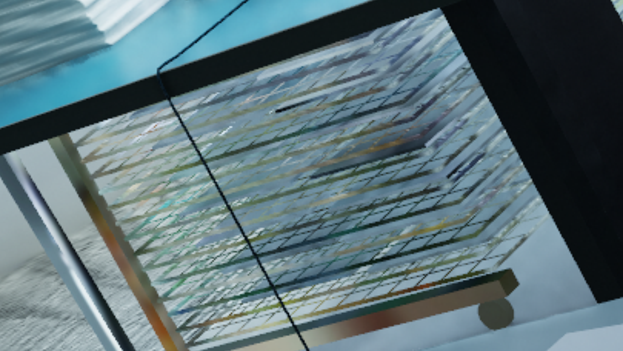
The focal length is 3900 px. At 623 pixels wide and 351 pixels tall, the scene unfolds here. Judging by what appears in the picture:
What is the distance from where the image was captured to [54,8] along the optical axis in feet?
15.656

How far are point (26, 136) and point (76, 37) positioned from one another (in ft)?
0.675

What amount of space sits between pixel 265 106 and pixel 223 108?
135 mm

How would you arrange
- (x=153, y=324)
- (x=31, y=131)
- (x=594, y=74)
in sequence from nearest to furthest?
(x=31, y=131) → (x=594, y=74) → (x=153, y=324)

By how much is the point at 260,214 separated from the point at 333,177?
0.266 m

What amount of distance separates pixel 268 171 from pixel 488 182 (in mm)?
394

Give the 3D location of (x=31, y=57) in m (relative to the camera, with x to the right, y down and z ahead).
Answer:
(-0.347, -0.146, 4.832)

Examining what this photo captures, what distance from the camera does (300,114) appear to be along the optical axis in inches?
216.40

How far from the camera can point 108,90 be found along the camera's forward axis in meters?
4.509

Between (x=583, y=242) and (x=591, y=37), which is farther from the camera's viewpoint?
(x=591, y=37)

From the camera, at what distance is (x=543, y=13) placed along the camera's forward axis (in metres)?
5.366

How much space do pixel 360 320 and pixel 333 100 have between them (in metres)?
0.321

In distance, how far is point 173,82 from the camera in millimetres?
4440

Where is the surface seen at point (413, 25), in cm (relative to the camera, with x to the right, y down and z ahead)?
(14.6, -21.6, 562.4)

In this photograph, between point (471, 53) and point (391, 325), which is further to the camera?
point (391, 325)

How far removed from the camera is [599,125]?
212.64 inches

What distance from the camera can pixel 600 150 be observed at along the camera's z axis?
5.399 metres

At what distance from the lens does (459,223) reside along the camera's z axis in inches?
213.61

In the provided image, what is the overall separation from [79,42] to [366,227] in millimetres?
876

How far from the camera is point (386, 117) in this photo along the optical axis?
5.576 meters

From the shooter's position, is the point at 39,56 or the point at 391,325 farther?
the point at 391,325

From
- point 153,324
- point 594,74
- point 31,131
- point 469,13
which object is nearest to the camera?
point 469,13

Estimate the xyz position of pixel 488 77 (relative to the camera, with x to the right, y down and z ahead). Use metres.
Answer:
(0.191, -0.105, 4.208)
